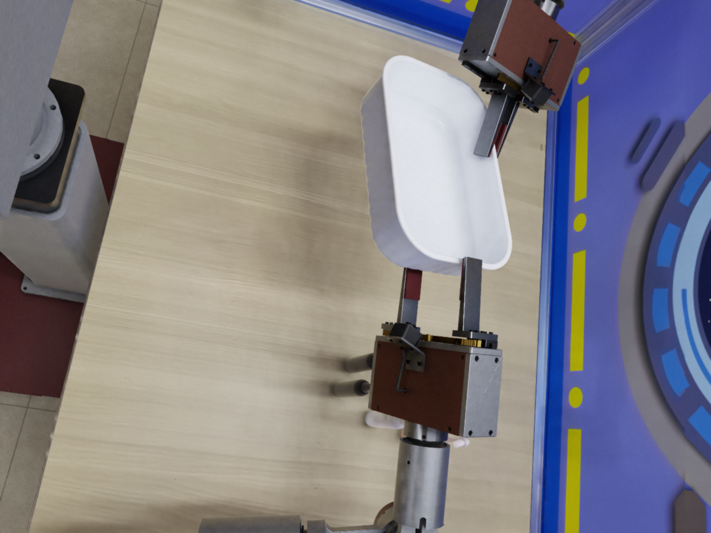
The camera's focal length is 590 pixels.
far object the black electric toothbrush at 366,360 vs pixel 188,93:
Pixel 188,93
far object the white storage box at 435,198 vs pixel 335,491:
Pixel 335,491
far object pixel 208,0 vs pixel 220,398:
Pixel 208,0
far object pixel 395,172 vs pixel 55,448:
Pixel 55,448
lens-to-pixel 445,154 distance:
738 millimetres
line length the black electric toothbrush at 366,360 to the white storage box at 435,198:
266 millimetres
